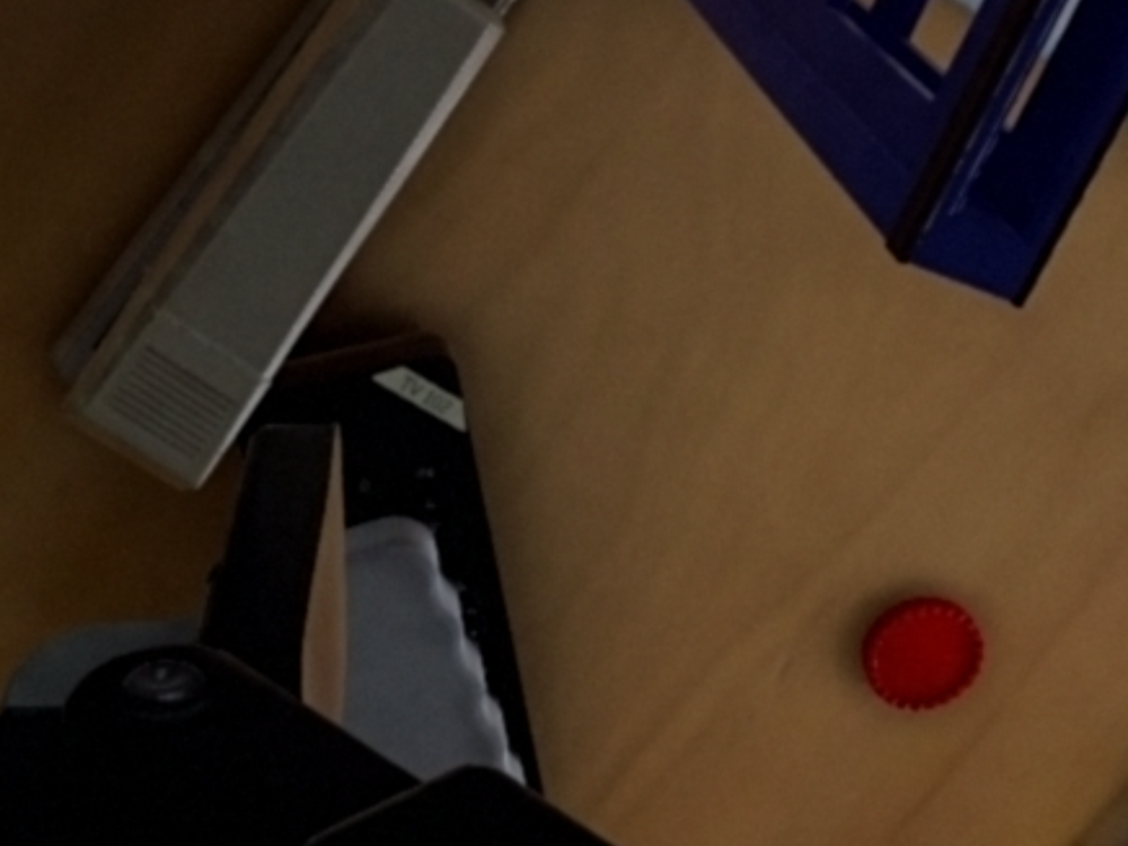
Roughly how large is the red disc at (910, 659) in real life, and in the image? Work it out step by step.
Physical span ≈ 3.2 cm
Endpoints: (869, 680), (977, 626)
Span in the image = sqrt((977 - 869)^2 + (680 - 626)^2) = 121 px
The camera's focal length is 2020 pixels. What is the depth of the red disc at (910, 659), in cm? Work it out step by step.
Distance from the camera = focal length * physical span / span in the image = 2020 * 3.2 / 121 = 53.4 cm
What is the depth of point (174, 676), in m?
0.116
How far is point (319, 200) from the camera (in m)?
0.428
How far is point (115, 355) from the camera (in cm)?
42.8
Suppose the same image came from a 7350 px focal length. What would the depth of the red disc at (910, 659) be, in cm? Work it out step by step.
Distance from the camera = focal length * physical span / span in the image = 7350 * 3.2 / 121 = 194.4 cm
